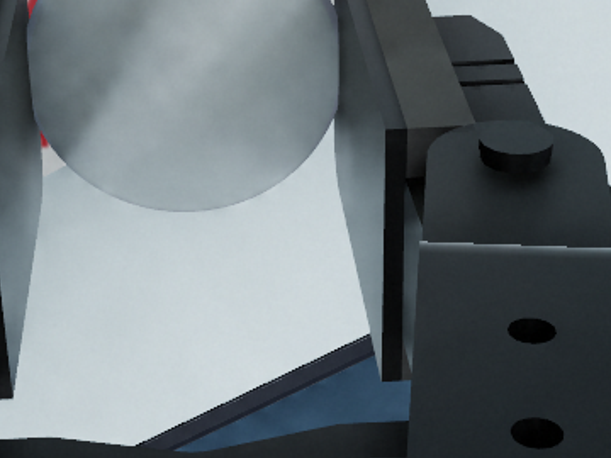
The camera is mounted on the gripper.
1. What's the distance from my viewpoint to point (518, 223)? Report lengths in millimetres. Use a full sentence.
Along the camera's viewing axis, point (518, 223) is 108 millimetres out.
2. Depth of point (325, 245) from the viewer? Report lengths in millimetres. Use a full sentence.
Point (325, 245) is at a depth of 227 millimetres.
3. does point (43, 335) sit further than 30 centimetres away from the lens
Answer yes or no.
No
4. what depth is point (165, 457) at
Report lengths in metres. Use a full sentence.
In this image, the depth of point (165, 457) is roughly 0.090 metres.
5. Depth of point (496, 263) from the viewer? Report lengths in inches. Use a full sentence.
Looking through the camera, point (496, 263) is about 3.7 inches away.
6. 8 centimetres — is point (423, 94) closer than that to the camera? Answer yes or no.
No
